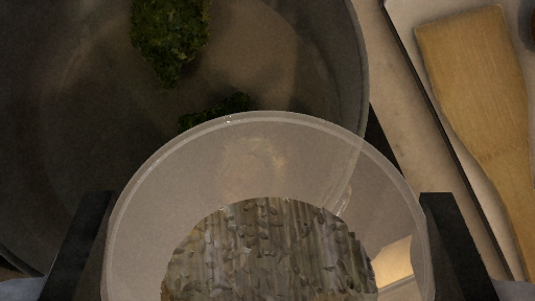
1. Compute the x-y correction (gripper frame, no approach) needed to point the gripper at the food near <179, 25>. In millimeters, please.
left by 50, down by 29
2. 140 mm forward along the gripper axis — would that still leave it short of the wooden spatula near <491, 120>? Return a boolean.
True
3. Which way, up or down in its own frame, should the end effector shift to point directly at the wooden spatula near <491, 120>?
down
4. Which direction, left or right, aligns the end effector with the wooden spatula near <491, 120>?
right
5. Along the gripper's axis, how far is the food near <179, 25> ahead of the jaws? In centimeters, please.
21.4
